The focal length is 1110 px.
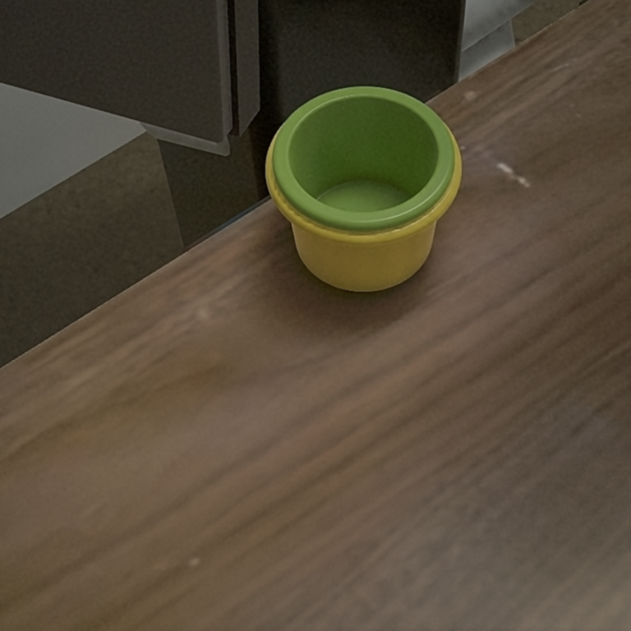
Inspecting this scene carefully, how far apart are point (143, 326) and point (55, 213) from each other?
1168 millimetres

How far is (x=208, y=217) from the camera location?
2.688 feet

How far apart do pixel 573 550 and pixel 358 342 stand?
84 mm

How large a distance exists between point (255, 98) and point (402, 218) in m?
0.15

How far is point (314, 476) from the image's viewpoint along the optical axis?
0.990 feet

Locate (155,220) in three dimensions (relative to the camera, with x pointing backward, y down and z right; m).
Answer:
(-1.440, -0.123, -0.207)

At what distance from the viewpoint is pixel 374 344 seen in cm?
32.3

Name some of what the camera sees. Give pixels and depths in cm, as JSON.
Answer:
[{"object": "small yellow green container", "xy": [380, 260], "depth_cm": 31.6}, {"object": "small green yellow cup", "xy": [393, 173], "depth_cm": 34.3}]

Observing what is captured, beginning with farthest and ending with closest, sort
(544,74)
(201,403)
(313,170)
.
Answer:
1. (544,74)
2. (313,170)
3. (201,403)

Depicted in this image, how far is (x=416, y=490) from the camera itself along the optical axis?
298 mm

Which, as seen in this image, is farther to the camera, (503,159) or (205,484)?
(503,159)

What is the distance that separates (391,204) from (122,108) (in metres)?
0.20

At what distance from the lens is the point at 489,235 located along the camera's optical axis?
342mm

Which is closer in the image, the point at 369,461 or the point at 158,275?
the point at 369,461

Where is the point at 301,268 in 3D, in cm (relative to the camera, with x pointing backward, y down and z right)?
(-33.8, -1.4, -0.4)

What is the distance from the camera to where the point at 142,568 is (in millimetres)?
290

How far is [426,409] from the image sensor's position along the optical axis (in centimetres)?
31.1

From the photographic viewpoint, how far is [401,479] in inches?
11.81
